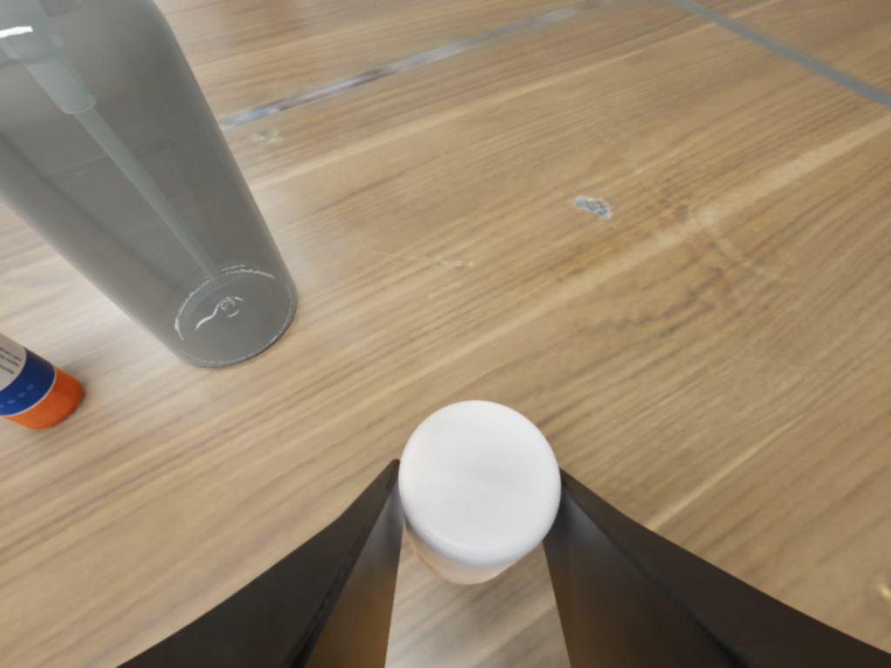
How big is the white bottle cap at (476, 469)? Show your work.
True size ≈ 3.4 cm
Opposite edges: (463, 402), (497, 574)
Apparent size = sqrt((497 - 463)^2 + (574 - 402)^2) = 175 px
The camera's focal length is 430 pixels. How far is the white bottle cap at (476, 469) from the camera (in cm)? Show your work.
Depth = focal length * true size / apparent size = 430 * 3.4 / 175 = 8.4 cm
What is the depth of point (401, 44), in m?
0.38
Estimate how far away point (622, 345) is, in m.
0.22
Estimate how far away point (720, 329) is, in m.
0.22
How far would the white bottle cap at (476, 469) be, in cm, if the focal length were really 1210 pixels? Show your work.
Depth = focal length * true size / apparent size = 1210 * 3.4 / 175 = 23.5 cm
